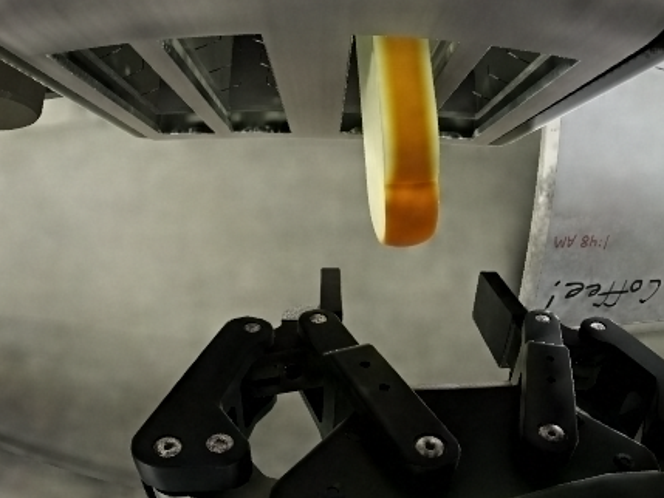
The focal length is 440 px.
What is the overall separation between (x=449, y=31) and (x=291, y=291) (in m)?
0.279

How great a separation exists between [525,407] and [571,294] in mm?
306

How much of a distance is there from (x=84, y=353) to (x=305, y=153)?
29.1cm

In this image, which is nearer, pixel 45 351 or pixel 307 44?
pixel 307 44

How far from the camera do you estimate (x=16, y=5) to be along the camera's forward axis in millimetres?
93

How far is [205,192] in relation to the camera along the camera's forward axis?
37.5 cm

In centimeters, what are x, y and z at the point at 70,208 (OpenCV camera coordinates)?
(-26.0, -3.9, 38.0)

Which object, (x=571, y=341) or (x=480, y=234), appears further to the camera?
(x=480, y=234)

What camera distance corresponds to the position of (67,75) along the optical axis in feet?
0.487

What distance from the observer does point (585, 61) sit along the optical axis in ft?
0.426

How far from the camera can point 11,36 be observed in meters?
0.108

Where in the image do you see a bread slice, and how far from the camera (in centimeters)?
[393, 127], 15.4 centimeters

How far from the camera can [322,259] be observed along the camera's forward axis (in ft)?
1.217

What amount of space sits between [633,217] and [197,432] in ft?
1.222

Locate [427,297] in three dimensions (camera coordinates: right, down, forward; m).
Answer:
(0.082, 0.042, 0.367)

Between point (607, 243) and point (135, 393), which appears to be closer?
point (607, 243)

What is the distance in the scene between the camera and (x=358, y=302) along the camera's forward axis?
0.369 metres

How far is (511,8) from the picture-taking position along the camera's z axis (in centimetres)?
10.4
